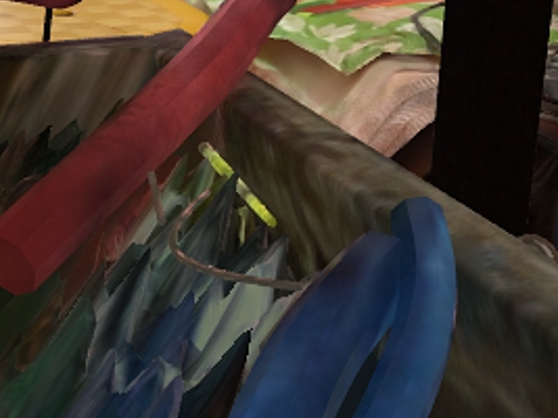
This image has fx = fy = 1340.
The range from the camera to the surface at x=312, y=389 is 17.5cm.
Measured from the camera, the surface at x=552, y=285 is 19.1cm away.
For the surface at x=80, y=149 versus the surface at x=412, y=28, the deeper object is the surface at x=412, y=28.
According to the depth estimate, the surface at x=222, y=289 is 22.9cm from the camera.
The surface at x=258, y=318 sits 21.4cm from the camera.
